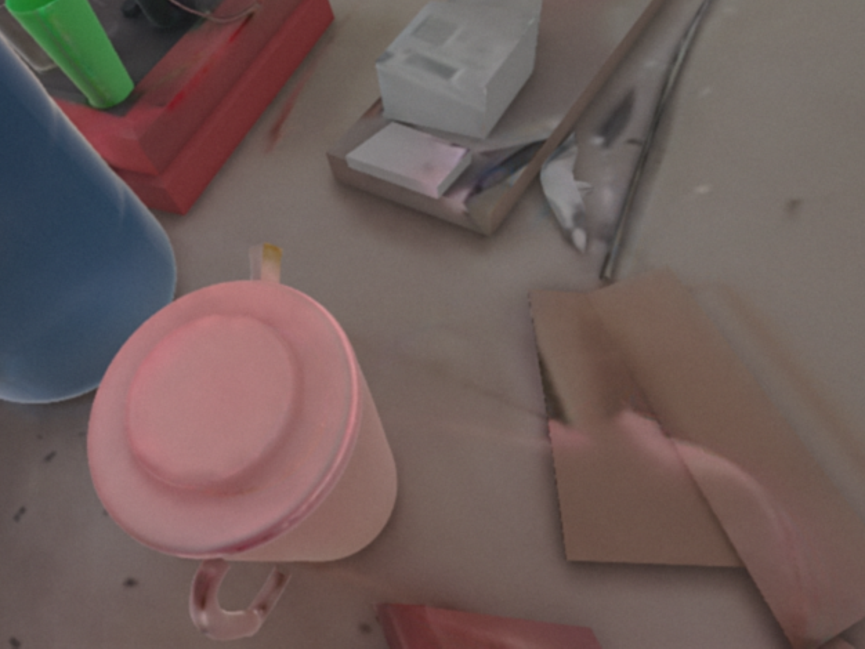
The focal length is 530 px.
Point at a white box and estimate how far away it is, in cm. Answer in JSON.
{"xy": [453, 64], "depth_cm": 55.7}
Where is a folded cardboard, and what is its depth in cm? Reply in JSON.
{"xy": [670, 396], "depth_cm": 44.9}
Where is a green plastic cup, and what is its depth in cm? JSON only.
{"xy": [43, 10], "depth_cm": 52.8}
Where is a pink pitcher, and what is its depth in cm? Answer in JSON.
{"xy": [311, 540], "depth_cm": 29.5}
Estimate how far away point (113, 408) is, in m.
0.284
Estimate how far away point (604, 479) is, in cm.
43.6
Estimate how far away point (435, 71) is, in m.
0.555
